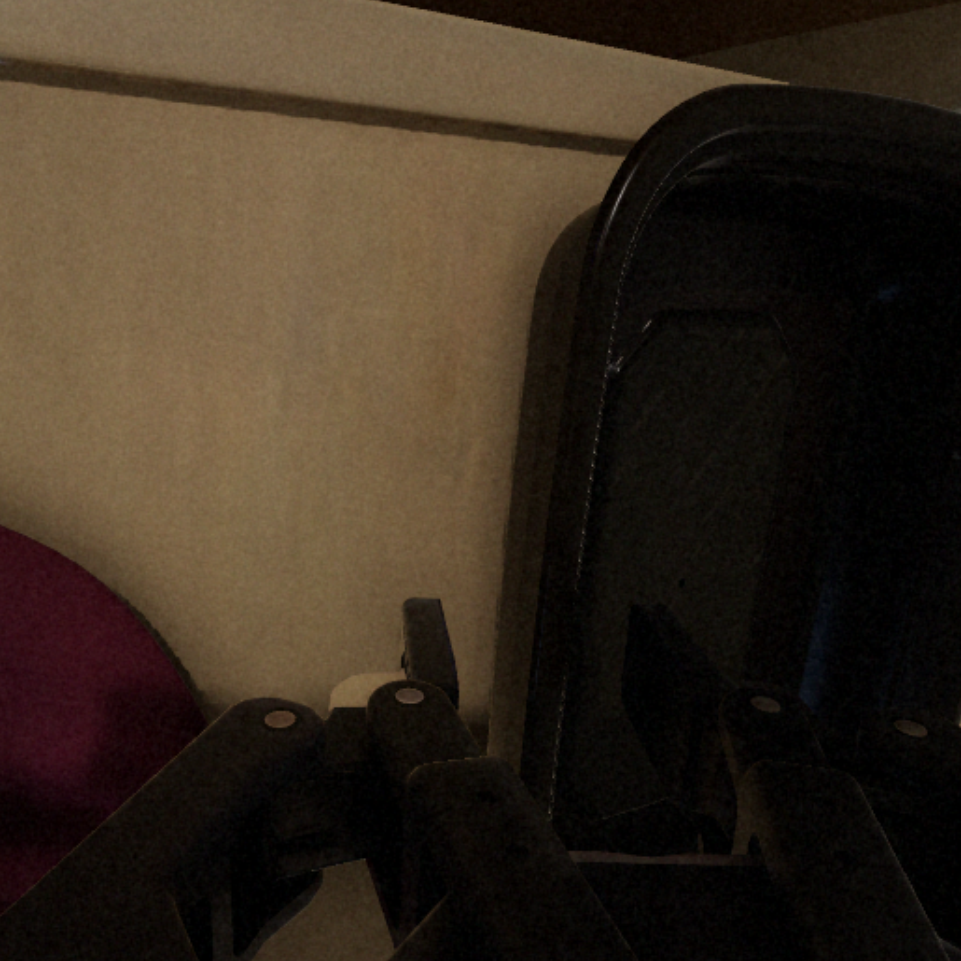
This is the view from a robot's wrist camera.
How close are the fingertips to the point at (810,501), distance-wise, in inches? Estimated at 4.8 inches.
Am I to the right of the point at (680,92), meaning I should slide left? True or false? False.
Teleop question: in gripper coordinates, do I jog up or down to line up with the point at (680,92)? It's up in the gripper's frame.
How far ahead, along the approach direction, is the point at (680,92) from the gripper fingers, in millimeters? Around 44 millimeters forward.
